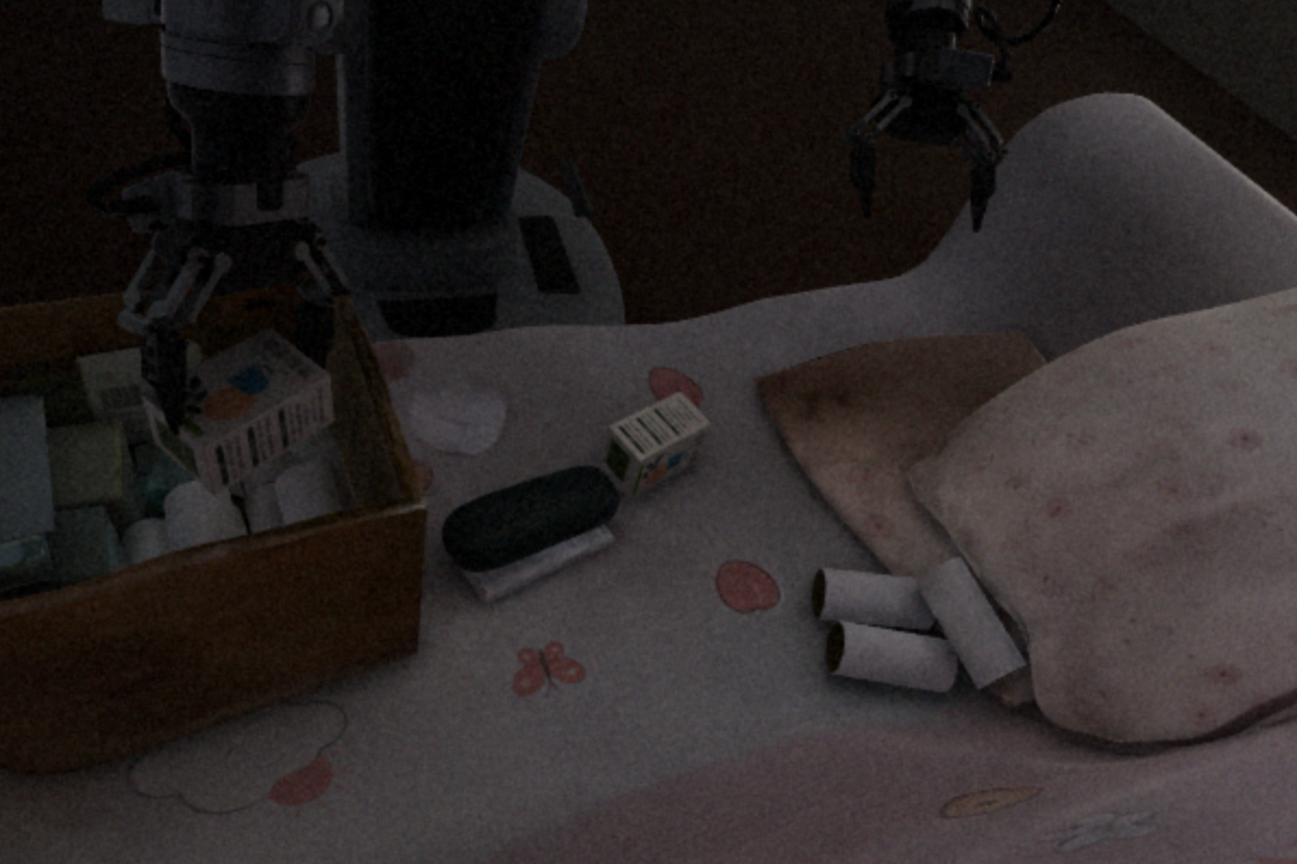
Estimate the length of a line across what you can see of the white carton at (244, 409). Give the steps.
Real span ≈ 10.1 cm
Edges: (165, 451), (321, 369)
Span in the image = √((321 − 165)² + (451 − 369)²) = 176 px
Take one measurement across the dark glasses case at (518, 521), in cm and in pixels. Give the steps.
Real span ≈ 15.8 cm
Edges: (446, 550), (613, 483)
Span in the image = √((613 − 446)² + (550 − 483)²) = 180 px
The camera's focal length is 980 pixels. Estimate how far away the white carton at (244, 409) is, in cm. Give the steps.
Distance from the camera = focal length × real span ÷ span in the image = 980 × 10.1 ÷ 176 = 56.2 cm
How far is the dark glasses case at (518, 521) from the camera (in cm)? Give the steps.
Distance from the camera = focal length × real span ÷ span in the image = 980 × 15.8 ÷ 180 = 86.0 cm
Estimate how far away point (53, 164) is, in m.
1.76
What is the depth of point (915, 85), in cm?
84.3
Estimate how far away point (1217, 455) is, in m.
0.74
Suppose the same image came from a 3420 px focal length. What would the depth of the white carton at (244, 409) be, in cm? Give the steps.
Distance from the camera = focal length × real span ÷ span in the image = 3420 × 10.1 ÷ 176 = 196.3 cm
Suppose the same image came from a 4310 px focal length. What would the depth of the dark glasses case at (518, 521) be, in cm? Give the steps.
Distance from the camera = focal length × real span ÷ span in the image = 4310 × 15.8 ÷ 180 = 378.3 cm
